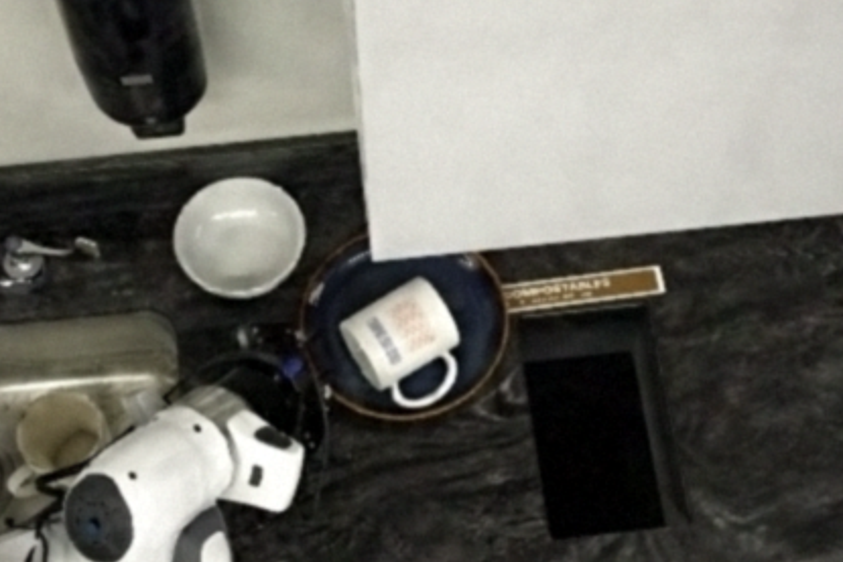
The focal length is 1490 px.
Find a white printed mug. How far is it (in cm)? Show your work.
Location: (417, 339)
Endpoints: (380, 299), (439, 397)
Span in the image = √((439 - 380)² + (397 - 299)²) = 114 px
True span ≈ 11.9 cm
Distance from the camera = focal length × true span / span in the image = 1490 × 11.9 / 114 = 155.5 cm
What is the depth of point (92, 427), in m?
1.67
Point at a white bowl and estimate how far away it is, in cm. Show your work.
Location: (230, 254)
Endpoints: (195, 280), (285, 190)
Span in the image = √((285 - 195)² + (280 - 190)²) = 127 px
True span ≈ 13.7 cm
Distance from the camera = focal length × true span / span in the image = 1490 × 13.7 / 127 = 160.7 cm
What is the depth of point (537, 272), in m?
1.62
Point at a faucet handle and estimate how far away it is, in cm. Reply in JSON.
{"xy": [82, 254], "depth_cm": 154.5}
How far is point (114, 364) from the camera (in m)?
1.71
